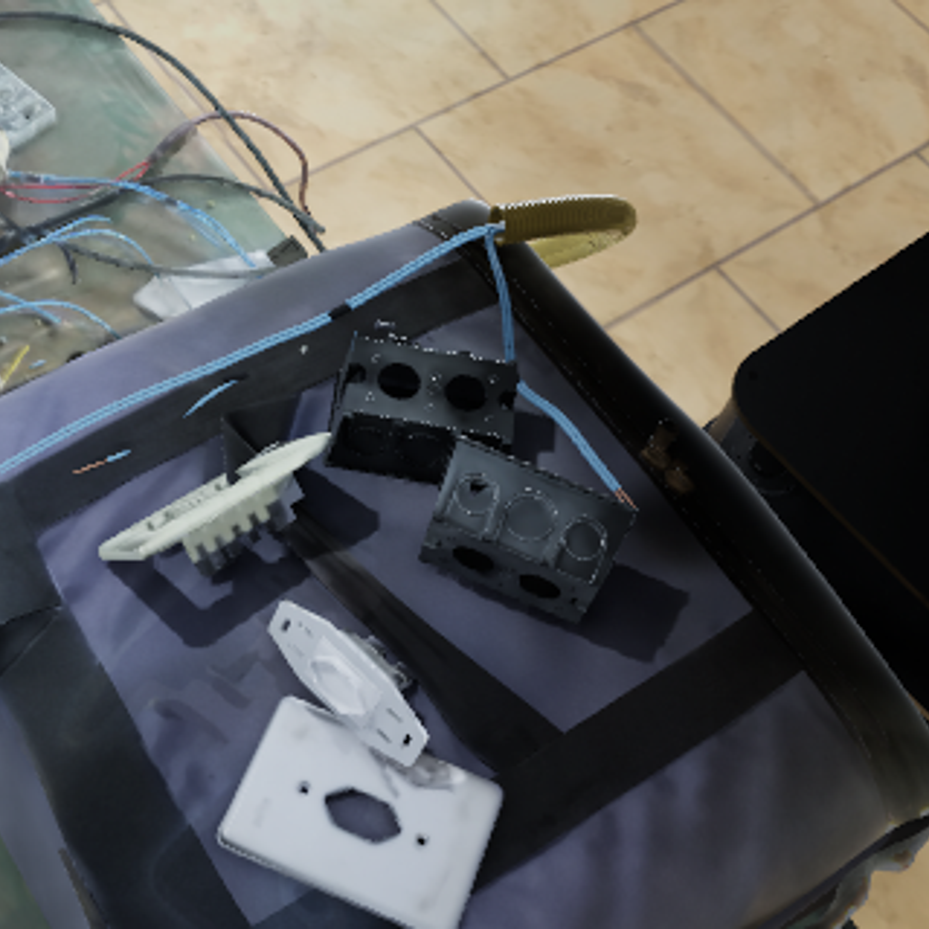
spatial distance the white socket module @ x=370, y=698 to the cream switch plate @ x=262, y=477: 5 in
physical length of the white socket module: 4 in
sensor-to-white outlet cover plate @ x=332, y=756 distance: 28 in
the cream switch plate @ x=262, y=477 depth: 29 in
